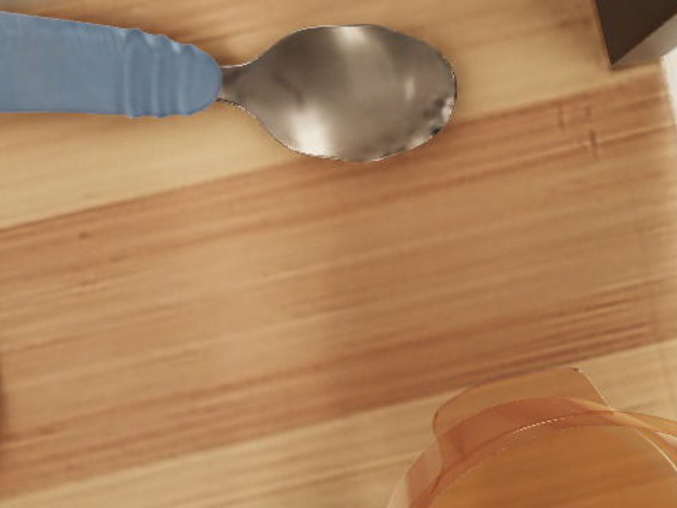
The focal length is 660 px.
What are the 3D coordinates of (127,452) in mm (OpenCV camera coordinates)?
(-48, 45, 154)

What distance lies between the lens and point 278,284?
154 mm

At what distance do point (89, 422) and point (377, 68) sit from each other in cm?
10.4

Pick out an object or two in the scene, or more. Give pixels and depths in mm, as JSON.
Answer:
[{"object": "spoon", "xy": [339, 91], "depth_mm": 153}]

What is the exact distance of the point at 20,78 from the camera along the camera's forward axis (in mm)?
139

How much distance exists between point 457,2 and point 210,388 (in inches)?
4.20

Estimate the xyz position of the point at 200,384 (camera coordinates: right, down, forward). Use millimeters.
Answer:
(-32, 30, 154)

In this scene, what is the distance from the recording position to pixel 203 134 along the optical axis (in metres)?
0.15

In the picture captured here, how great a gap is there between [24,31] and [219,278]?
0.213 ft

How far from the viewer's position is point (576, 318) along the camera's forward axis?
15.2 centimetres

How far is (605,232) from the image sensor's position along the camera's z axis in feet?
0.50

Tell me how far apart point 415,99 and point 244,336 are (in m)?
0.07

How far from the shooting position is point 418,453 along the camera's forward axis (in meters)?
0.15

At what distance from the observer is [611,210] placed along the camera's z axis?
0.499ft

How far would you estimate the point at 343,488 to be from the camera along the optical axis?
0.502ft
